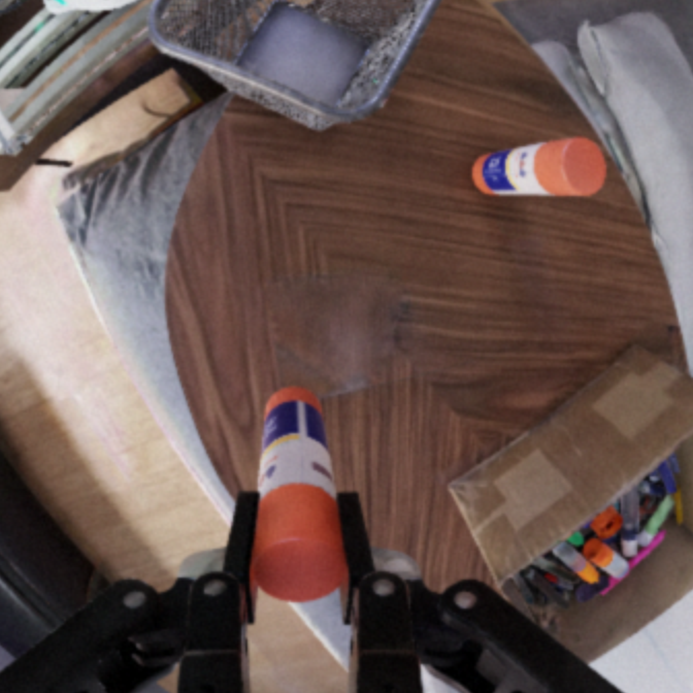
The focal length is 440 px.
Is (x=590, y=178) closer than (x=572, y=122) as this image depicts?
Yes

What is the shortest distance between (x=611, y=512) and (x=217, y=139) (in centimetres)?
40.2

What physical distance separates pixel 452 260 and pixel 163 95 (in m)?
1.206

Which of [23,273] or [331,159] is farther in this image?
[23,273]

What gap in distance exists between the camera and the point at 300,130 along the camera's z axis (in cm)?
24.5

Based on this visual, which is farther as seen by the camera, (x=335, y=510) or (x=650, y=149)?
(x=650, y=149)

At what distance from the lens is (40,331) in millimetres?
1246

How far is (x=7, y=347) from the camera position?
4.086 ft

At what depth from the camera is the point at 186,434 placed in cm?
87.1

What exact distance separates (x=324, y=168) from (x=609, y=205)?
0.212 m

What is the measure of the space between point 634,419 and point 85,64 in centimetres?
61.1

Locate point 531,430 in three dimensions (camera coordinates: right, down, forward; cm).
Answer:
(14.7, 6.4, 32.5)

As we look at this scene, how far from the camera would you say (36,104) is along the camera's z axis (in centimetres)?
36.2

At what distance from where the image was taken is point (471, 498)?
12.06 inches

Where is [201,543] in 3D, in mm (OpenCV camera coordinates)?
(-569, 793, 1582)

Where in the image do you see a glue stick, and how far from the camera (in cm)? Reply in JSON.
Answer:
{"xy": [300, 413], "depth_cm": 17.6}

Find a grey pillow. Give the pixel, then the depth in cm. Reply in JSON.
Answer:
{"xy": [687, 166], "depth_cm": 55.5}

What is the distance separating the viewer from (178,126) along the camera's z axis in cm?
69.7

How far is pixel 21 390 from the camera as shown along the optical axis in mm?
1301

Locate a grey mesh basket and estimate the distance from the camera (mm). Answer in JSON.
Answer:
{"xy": [343, 77], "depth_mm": 235}
